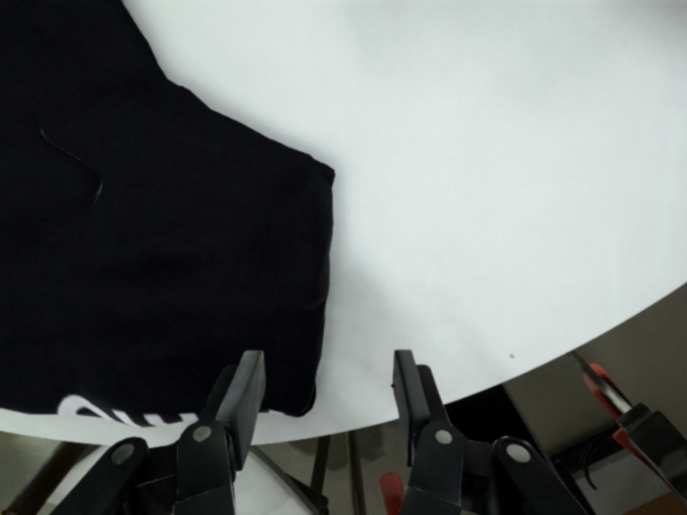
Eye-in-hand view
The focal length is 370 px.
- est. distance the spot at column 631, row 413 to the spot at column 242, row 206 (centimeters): 24
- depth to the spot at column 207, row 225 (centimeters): 18
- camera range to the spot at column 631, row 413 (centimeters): 20
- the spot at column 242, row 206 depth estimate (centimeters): 18
